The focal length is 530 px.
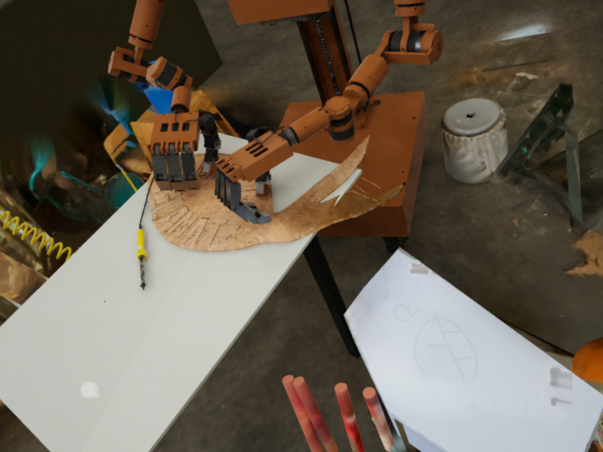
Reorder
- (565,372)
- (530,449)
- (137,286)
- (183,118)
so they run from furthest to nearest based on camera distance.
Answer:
1. (183,118)
2. (137,286)
3. (565,372)
4. (530,449)

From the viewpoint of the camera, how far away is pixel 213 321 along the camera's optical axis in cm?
114.2

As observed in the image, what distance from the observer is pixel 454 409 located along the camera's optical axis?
0.977 m

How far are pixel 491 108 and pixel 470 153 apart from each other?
0.607ft

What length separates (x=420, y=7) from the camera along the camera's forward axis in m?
1.323

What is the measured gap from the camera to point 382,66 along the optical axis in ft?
4.449

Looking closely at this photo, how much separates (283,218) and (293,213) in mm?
27

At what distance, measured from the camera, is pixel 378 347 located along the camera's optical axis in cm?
110.6

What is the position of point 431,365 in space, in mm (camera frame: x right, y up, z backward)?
(257, -276, -1046)

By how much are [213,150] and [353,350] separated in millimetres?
783

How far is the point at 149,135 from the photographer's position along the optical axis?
2227mm

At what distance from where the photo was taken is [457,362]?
1035mm

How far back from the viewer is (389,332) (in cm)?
112.1

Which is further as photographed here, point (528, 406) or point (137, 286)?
point (137, 286)

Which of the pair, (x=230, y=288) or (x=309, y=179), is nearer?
(x=230, y=288)

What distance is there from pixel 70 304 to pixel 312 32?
1.201 metres

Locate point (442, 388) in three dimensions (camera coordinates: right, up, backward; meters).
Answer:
(0.268, -0.309, -1.010)
